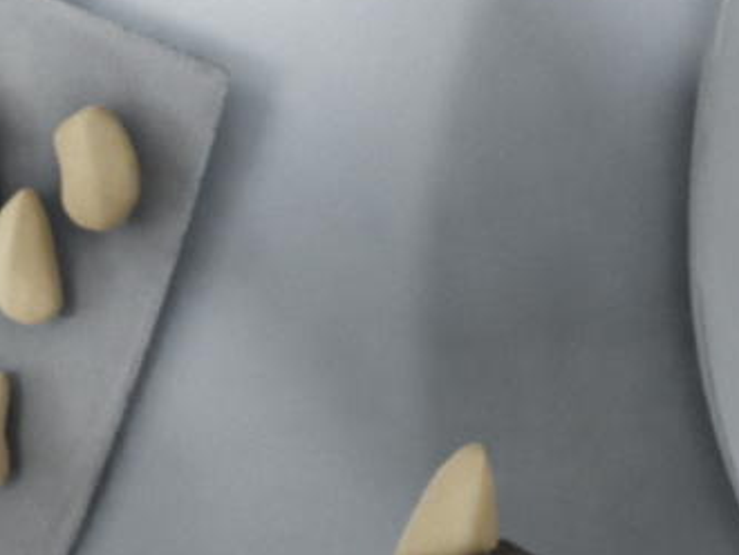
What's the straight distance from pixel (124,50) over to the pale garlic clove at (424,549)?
16.9 centimeters
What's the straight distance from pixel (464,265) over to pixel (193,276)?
6.8 centimeters
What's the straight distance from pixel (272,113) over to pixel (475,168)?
5.0 centimeters
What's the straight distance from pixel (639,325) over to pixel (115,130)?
13.3 centimeters
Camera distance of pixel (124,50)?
24.0 centimeters
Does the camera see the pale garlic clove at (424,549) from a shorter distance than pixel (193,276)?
yes
